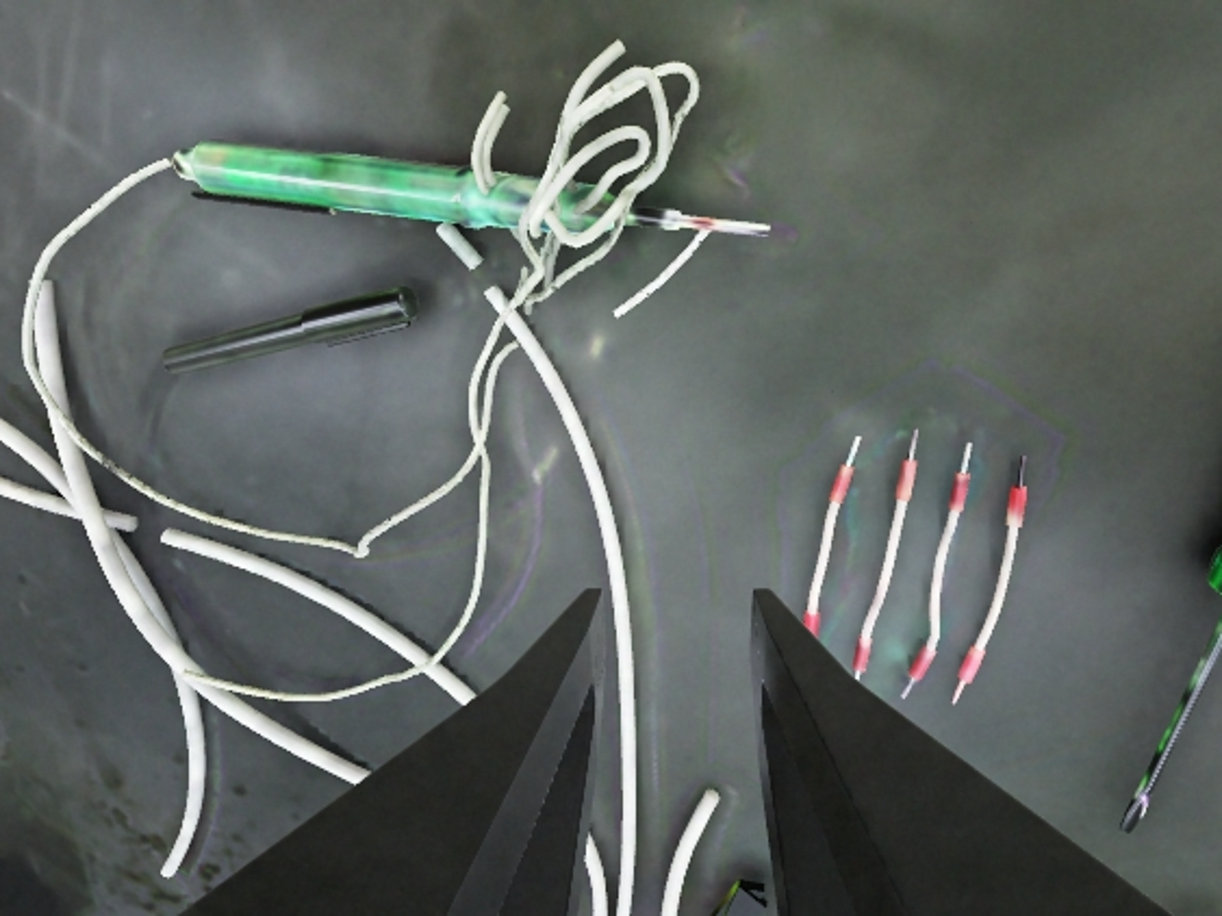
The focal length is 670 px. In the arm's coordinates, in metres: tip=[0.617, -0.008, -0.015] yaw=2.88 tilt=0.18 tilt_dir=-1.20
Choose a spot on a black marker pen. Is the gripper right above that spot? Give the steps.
Black marker pen: at (317, 322)
Going straight down, the gripper lands at: (708, 461)
Offset right in the image ≈ -0.103 m
Offset up in the image ≈ 0.040 m
Image right, in the arm's axes = (cos(yaw), sin(yaw)) = (cos(2.88), sin(2.88)) = (-0.966, 0.259)
Image up, in the arm's axes = (-sin(yaw), cos(yaw)) = (-0.259, -0.966)
Move = offset right × image right + offset up × image up = -0.103 × (-0.966, 0.259) + 0.040 × (-0.259, -0.966) = (0.089, -0.065) m
Target = tip + move = (0.617, -0.008) + (0.089, -0.065) = (0.706, -0.073) m
Distance to move = √(0.089² + (-0.065)²) = 0.110 m
Lined up (within 0.02 m)? 0.110 ≥ 0.02, so no
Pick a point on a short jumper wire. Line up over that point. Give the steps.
Short jumper wire: at (847, 469)
Going straight down, the gripper lands at: (708, 461)
Offset right in the image ≈ 0.037 m
Offset up in the image ≈ 0.001 m
Image right, in the arm's axes = (cos(yaw), sin(yaw)) = (cos(2.88), sin(2.88)) = (-0.966, 0.259)
Image up, in the arm's axes = (-sin(yaw), cos(yaw)) = (-0.259, -0.966)
Move = offset right × image right + offset up × image up = 0.037 × (-0.966, 0.259) + 0.001 × (-0.259, -0.966) = (-0.036, 0.009) m
Target = tip + move = (0.617, -0.008) + (-0.036, 0.009) = (0.581, 0.001) m
Distance to move = √((-0.036)² + 0.009²) = 0.037 m
Already lined up (within 0.02 m)? 0.037 ≥ 0.02, so no
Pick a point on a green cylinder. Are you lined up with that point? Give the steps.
Green cylinder: at (428, 187)
Going straight down, the gripper lands at: (708, 461)
Offset right in the image ≈ -0.067 m
Offset up in the image ≈ 0.073 m
Image right, in the arm's axes = (cos(yaw), sin(yaw)) = (cos(2.88), sin(2.88)) = (-0.966, 0.259)
Image up, in the arm's axes = (-sin(yaw), cos(yaw)) = (-0.259, -0.966)
Move = offset right × image right + offset up × image up = -0.067 × (-0.966, 0.259) + 0.073 × (-0.259, -0.966) = (0.046, -0.088) m
Target = tip + move = (0.617, -0.008) + (0.046, -0.088) = (0.663, -0.096) m
Distance to move = √(0.046² + (-0.088)²) = 0.099 m
Lined up (within 0.02 m)? 0.099 ≥ 0.02, so no
